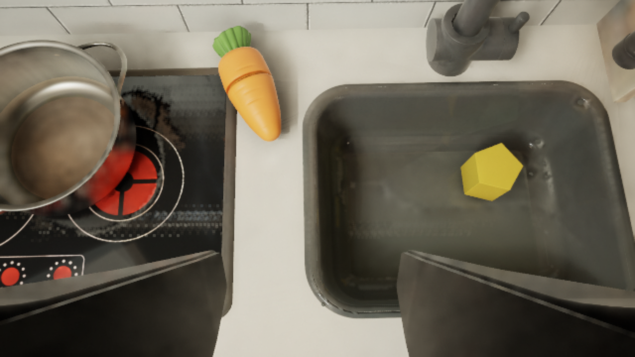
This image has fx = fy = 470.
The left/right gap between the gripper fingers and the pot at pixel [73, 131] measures 19 cm left.
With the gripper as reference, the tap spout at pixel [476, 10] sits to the right.
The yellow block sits 31 cm from the gripper's fingertips.
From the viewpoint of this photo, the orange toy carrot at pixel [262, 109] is 34 cm away.
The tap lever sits 31 cm from the gripper's fingertips.
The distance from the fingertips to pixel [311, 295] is 24 cm.
